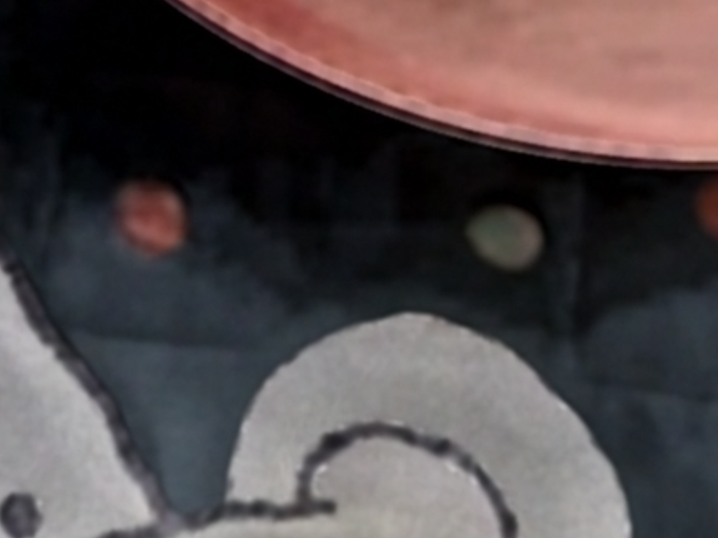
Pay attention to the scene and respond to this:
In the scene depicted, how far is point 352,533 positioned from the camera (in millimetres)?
123

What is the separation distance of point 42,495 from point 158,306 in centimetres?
2.7

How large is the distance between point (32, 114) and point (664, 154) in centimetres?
8.2

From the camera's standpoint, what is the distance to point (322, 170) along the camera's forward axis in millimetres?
126

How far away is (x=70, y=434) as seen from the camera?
12.3 centimetres

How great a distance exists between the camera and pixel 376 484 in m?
0.12

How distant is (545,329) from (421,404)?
0.062ft

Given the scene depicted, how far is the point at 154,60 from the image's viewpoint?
126 mm

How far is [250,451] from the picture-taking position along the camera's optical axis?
12.4cm

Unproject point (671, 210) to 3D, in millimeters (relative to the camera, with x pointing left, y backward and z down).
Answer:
(-42, -127, -8)

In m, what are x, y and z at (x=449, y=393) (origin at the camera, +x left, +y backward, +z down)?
(-0.012, -0.125, 0.015)

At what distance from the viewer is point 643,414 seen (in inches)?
4.96

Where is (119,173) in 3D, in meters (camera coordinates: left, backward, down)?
(0.032, -0.124, -0.013)

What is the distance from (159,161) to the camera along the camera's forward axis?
124mm

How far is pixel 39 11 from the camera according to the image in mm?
126
